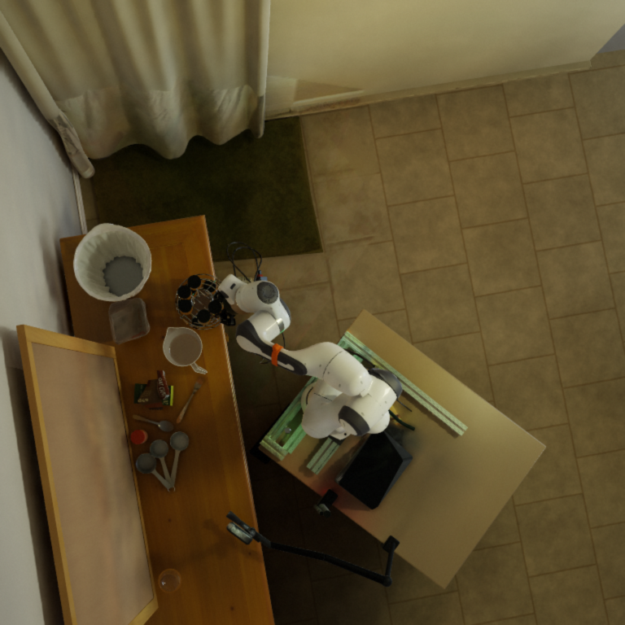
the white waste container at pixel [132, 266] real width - 25cm
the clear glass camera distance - 367cm
